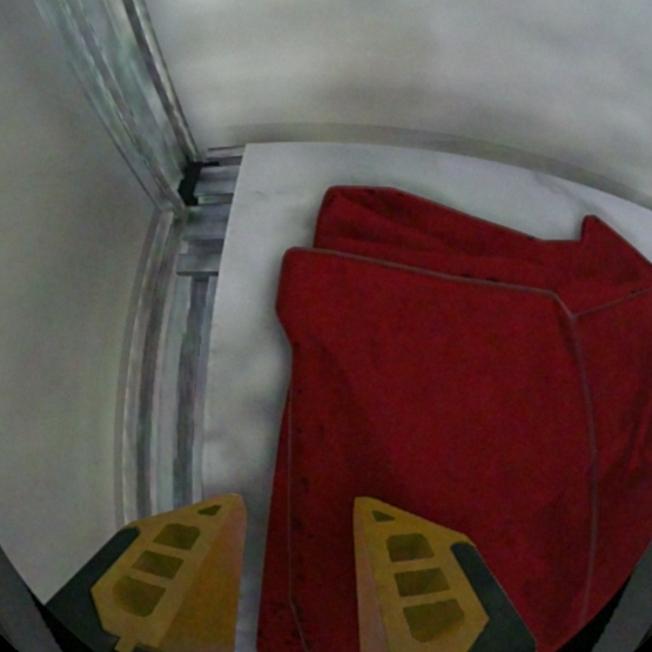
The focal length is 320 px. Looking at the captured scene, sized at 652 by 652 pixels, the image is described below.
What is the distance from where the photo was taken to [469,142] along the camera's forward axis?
0.518ft

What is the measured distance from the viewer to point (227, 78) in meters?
0.120

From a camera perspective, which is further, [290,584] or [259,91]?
[259,91]

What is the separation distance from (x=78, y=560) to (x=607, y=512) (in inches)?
10.08

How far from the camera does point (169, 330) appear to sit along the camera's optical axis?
5.49 inches

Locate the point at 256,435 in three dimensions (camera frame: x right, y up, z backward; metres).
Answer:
(-0.025, -0.040, -0.110)

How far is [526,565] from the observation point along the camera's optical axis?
88mm

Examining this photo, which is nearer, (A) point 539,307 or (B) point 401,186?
(A) point 539,307

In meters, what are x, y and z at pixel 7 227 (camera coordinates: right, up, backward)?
(-0.116, 0.033, -0.069)

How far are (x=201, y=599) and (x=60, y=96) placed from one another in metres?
0.182

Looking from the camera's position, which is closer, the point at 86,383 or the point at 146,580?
the point at 146,580

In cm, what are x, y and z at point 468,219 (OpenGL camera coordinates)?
(6.6, 4.9, -13.2)

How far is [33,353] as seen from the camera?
89 millimetres

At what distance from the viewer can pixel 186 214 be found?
18.5 centimetres

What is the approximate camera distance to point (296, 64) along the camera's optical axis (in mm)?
115

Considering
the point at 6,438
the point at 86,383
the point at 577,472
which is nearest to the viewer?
the point at 6,438

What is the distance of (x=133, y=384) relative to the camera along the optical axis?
0.155 metres

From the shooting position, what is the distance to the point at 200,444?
0.413 ft

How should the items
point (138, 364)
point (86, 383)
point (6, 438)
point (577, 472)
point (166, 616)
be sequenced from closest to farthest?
1. point (166, 616)
2. point (6, 438)
3. point (577, 472)
4. point (86, 383)
5. point (138, 364)

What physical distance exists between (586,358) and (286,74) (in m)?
0.200

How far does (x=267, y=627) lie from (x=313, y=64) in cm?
24.7

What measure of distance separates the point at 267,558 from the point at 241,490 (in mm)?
28

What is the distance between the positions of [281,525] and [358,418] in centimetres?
4.8
